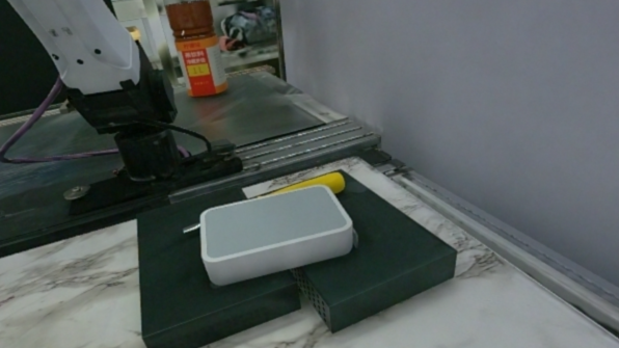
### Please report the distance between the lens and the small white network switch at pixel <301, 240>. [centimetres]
25.1 centimetres

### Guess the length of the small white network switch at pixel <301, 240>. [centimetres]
10.4 centimetres

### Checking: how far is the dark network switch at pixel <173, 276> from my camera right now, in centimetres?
26.9 centimetres

